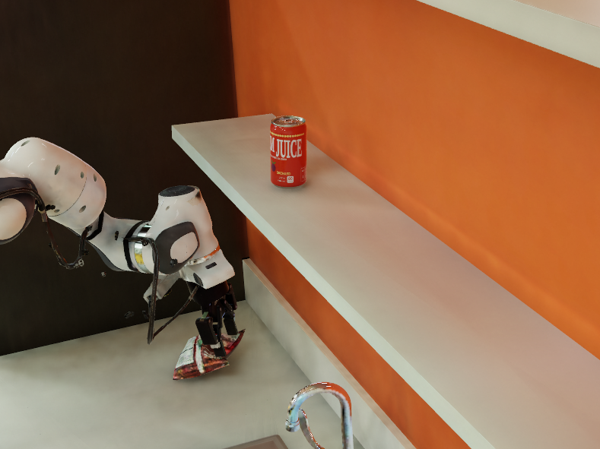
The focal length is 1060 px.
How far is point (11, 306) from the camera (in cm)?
222.1
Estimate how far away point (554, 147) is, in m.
1.16
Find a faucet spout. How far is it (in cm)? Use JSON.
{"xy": [299, 398], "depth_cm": 161.4}
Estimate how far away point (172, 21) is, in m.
2.13
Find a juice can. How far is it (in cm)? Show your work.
Location: (294, 171)
Edges: (288, 115), (288, 188)
Apparent span = 188 - 115 = 73 px
Real span ≈ 11.6 cm
Depth = focal length · real span / apparent span = 1060 · 11.6 / 73 = 168.4 cm
